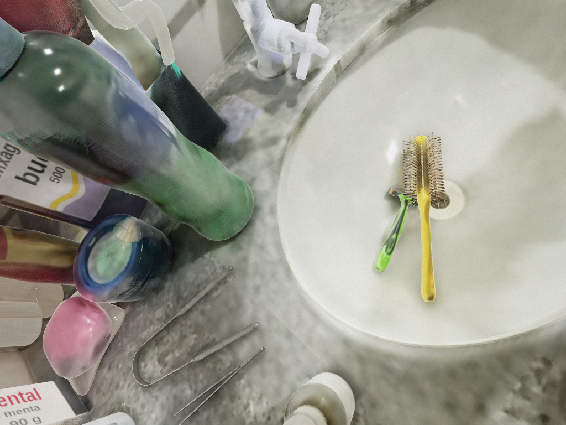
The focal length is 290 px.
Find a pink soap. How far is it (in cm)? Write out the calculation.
Position in the image: (70, 348)
Edges: (47, 325), (103, 353)
Size in the image = √((103 - 47)² + (353 - 325)²) = 63 px
Actual size ≈ 5.9 cm
Distance = focal length × actual size / size in the image = 290 × 5.9 / 63 = 27.2 cm
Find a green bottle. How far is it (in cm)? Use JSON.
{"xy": [135, 141], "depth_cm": 15.0}
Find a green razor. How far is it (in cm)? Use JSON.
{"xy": [391, 242], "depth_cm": 32.1}
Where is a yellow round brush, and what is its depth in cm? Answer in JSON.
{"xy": [427, 278], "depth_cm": 27.8}
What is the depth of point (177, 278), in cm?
27.7
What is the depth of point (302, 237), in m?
0.30
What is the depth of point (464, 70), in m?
0.35
